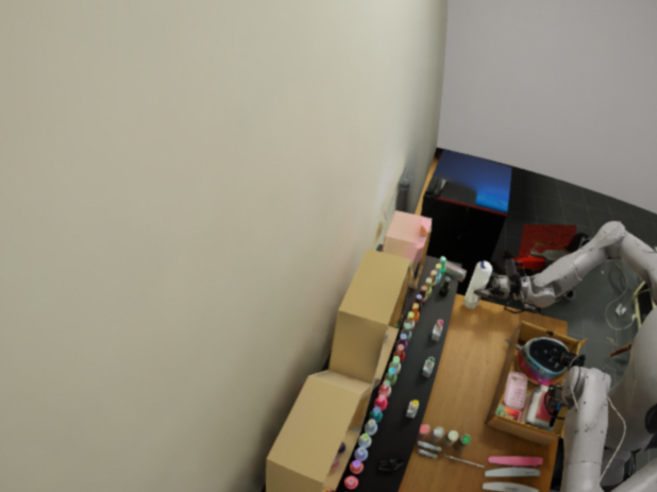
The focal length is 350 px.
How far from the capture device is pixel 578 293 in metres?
2.061

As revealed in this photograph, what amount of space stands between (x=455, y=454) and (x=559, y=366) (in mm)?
418

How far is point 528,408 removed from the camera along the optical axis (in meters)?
0.825

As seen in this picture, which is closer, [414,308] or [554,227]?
[414,308]

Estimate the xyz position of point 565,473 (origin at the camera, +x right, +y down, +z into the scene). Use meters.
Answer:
(0.459, 0.444, 0.473)

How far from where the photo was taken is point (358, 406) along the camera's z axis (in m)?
0.731

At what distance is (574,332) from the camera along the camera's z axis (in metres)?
1.867

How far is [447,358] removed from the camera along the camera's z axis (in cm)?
105.2

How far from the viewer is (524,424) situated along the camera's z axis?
0.769m

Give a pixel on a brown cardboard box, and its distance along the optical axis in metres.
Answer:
(525, 327), 1.003 metres

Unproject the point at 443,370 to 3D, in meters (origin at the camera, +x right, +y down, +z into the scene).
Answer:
(0.365, 0.394, 1.025)

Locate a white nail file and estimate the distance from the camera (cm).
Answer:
(521, 488), 72.0 cm

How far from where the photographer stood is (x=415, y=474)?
2.656 feet

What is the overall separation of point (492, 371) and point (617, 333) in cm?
167.2

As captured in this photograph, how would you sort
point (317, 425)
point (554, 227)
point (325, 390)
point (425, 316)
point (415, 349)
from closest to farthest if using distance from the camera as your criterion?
point (317, 425), point (325, 390), point (415, 349), point (425, 316), point (554, 227)

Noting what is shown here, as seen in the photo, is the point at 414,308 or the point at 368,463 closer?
the point at 368,463

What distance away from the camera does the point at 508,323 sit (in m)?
1.110

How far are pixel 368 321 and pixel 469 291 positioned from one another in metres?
0.589

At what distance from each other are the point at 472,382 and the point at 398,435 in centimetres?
37.0
